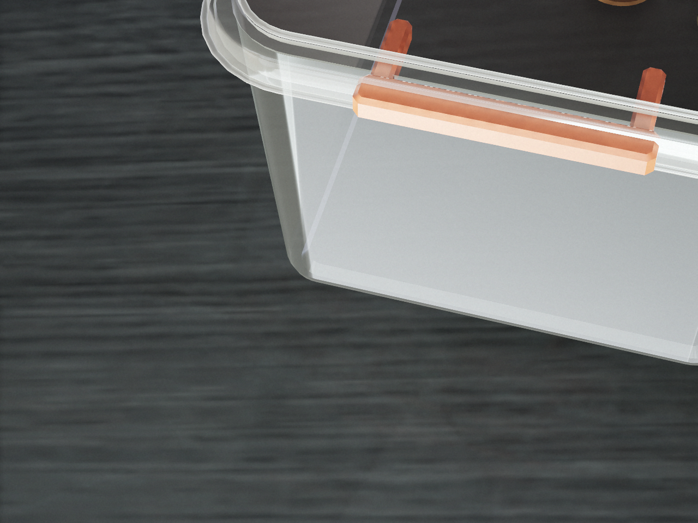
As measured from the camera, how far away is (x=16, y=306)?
41.3 centimetres

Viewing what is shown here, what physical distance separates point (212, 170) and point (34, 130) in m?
0.050

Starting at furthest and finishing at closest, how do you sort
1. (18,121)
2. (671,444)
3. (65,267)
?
(18,121), (65,267), (671,444)

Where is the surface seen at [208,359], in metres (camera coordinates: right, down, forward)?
(-0.034, 0.024, 0.402)

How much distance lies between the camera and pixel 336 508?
1.240ft

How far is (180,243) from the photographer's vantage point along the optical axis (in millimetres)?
423

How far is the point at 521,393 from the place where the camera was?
0.395 m

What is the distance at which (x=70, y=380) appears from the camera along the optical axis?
400 millimetres

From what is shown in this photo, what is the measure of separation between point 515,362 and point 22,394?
4.63 inches

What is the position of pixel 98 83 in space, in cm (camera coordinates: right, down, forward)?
(-6.8, -4.9, 45.6)

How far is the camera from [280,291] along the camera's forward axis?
0.414 metres

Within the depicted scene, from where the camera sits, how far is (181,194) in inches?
17.03

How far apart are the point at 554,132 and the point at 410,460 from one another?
9.9cm

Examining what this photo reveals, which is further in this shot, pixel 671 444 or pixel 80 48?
pixel 80 48

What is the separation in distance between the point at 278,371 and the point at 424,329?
0.037 m

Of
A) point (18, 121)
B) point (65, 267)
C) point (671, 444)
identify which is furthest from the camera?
point (18, 121)

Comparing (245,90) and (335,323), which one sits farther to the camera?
(245,90)

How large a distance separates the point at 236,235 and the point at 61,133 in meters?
0.059

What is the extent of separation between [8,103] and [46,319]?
7.3cm

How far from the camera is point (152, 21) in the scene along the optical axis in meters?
0.469

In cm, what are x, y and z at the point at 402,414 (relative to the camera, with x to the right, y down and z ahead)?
(1.2, 3.6, 39.2)

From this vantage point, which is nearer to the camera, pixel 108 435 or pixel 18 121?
pixel 108 435

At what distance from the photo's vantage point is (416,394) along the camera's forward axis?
1.297 ft
